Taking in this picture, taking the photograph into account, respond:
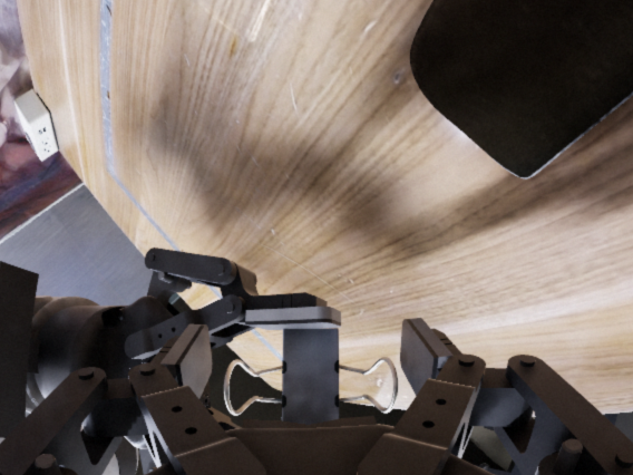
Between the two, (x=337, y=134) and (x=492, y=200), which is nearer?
(x=492, y=200)

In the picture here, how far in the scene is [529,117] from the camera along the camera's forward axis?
0.317 feet

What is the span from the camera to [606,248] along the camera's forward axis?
0.130 m

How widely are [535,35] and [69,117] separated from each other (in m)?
0.583

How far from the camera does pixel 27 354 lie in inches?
5.76

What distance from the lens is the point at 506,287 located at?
0.182 m

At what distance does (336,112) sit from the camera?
17.8cm

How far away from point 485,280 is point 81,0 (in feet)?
1.251

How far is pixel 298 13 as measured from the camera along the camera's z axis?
0.150 metres

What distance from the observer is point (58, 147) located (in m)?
0.618

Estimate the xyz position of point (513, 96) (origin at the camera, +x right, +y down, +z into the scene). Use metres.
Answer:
(0.059, -0.041, 0.096)

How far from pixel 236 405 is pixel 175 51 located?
6.128 feet

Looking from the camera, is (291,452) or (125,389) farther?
(125,389)

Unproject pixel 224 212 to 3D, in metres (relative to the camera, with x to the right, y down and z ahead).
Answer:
(-0.082, -0.022, 0.326)

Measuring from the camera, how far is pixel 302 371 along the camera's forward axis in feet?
0.522

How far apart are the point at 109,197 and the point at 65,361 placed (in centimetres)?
49.1
